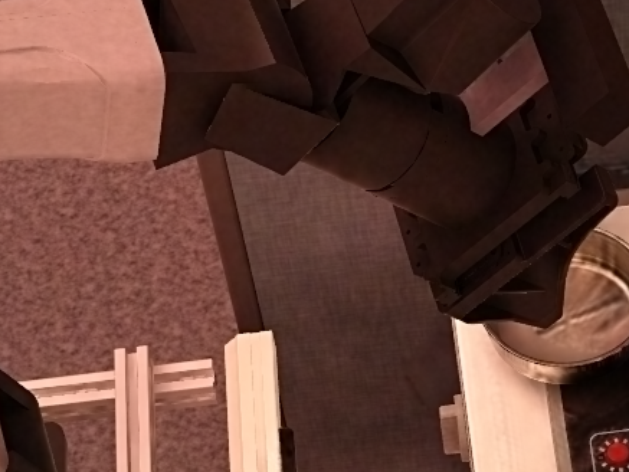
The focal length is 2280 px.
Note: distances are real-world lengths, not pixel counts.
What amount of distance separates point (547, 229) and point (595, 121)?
0.267 ft

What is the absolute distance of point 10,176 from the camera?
2.247 meters

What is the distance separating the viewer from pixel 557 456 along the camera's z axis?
1.240m

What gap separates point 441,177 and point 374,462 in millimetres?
721

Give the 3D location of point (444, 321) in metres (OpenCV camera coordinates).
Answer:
(0.089, 0.059, 1.561)

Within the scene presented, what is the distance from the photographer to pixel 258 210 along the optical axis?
1.450 meters

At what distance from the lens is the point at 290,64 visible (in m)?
0.920

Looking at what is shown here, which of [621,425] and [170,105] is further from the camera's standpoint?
[621,425]

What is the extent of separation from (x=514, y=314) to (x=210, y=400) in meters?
0.282

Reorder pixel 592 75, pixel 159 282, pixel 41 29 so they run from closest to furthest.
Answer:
pixel 41 29, pixel 592 75, pixel 159 282

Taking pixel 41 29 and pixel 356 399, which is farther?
pixel 356 399

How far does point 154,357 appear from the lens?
2097 millimetres

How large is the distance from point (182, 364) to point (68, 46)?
0.452 metres

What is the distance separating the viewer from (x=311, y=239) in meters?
1.478

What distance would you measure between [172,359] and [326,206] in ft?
2.200

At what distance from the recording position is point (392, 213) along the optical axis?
57.55 inches

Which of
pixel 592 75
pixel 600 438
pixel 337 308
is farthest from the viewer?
pixel 337 308

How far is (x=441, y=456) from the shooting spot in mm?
1700

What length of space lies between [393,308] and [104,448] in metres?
0.572

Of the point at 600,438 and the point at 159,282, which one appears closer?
the point at 600,438

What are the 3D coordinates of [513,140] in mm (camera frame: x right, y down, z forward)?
(90, -43, 1034)

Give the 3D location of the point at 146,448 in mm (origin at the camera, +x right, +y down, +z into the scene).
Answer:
(-94, 118, 1274)

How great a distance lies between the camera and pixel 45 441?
1128 millimetres
